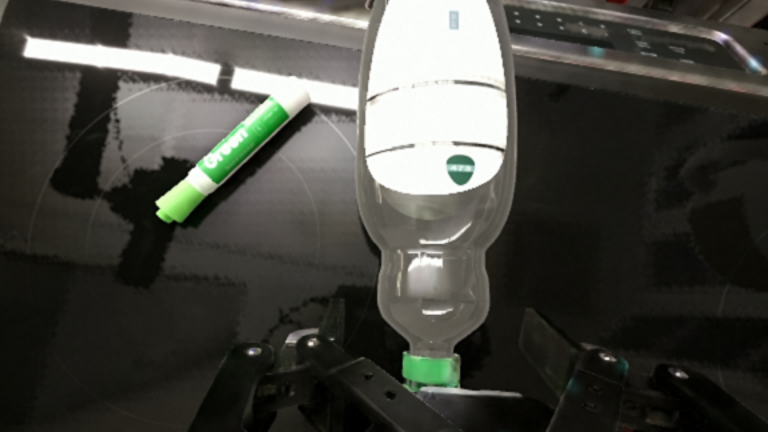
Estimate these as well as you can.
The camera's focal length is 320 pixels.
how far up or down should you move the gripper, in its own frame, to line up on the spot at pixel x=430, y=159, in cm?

up by 7.5

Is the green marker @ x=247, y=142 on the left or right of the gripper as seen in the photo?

left

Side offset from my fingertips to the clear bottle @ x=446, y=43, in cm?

right by 0.7

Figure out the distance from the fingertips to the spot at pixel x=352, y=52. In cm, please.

18.4

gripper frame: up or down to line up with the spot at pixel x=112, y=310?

down

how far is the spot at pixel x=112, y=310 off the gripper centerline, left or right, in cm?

left by 19.5

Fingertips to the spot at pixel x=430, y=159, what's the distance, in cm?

7.6

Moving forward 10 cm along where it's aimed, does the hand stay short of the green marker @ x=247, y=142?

Nope

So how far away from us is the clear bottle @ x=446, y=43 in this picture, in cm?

16.4

